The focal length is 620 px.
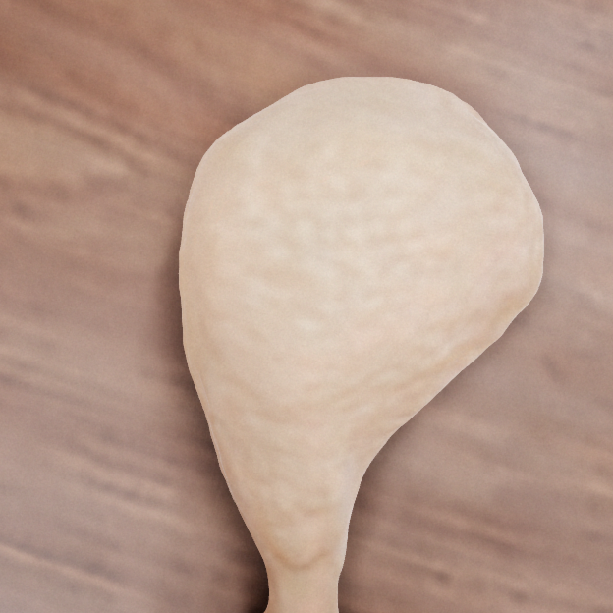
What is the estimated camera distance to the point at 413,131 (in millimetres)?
75

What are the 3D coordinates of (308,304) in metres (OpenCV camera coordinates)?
(0.000, 0.000, 0.073)

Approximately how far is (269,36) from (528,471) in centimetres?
9.0

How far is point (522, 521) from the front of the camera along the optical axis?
4.09 inches

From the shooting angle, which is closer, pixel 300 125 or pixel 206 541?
pixel 300 125

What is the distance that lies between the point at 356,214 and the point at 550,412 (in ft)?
0.190

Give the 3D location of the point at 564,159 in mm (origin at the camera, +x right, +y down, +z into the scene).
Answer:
(47, -27, 114)

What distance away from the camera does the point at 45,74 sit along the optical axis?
114mm

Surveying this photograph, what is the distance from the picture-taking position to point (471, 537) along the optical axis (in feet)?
0.339

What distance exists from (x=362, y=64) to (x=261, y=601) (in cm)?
9.6

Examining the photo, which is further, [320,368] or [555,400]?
[555,400]

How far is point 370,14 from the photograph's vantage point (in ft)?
0.386

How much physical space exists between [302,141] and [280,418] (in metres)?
0.034

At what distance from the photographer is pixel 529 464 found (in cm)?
10.6

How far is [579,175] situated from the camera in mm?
114

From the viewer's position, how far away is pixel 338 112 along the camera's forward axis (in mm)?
77

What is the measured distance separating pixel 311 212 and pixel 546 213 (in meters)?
0.058

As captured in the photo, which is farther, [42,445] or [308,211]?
[42,445]

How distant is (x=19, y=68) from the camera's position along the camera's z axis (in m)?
0.114

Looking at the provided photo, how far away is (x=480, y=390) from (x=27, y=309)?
8.0 centimetres

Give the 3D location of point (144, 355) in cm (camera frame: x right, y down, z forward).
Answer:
(-2.8, 0.8, 10.6)
